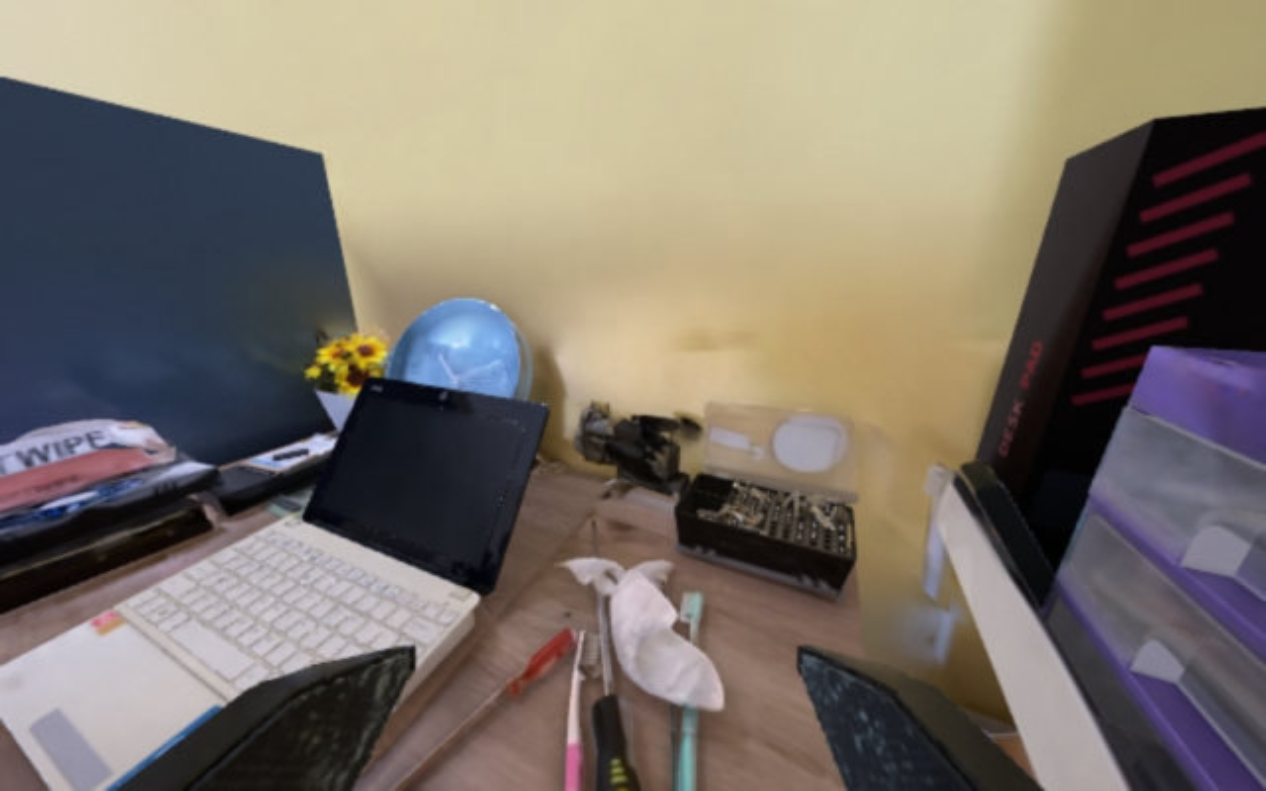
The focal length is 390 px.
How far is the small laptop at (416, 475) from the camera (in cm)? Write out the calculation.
Physical size ≈ 16.7 cm
Edges: (389, 557), (446, 387)
Size in pixels = sqrt((446 - 389)^2 + (557 - 387)^2) = 179 px
Distance from the camera = focal length * physical size / size in pixels = 390 * 16.7 / 179 = 36.4 cm
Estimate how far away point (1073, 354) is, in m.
0.233
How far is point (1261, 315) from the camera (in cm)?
19.9
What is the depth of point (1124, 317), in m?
0.219
